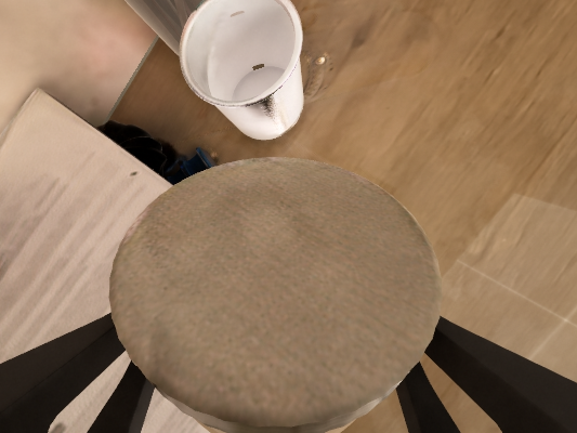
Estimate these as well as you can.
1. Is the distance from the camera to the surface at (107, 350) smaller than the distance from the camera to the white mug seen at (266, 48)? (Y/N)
Y
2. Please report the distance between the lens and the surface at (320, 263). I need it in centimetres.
7.2 centimetres
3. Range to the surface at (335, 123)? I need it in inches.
10.5 inches
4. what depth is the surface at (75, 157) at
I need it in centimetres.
20.5 centimetres
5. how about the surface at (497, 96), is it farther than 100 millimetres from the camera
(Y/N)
Y
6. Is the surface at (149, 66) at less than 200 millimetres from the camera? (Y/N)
N
